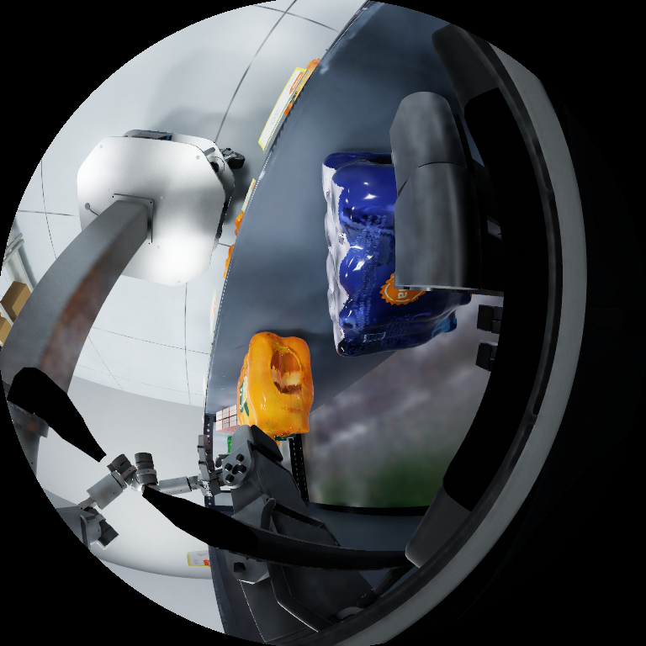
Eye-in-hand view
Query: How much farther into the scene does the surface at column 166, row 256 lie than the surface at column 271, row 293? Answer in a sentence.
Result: It's 35.0cm deeper.
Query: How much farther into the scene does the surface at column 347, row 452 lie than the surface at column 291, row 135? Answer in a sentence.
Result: It's 44.3cm deeper.
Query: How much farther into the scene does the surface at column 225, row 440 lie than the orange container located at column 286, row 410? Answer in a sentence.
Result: It's 79.1cm deeper.
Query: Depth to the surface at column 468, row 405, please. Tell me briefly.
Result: Roughly 32.8cm.
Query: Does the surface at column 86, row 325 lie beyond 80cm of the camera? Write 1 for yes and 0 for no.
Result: 0
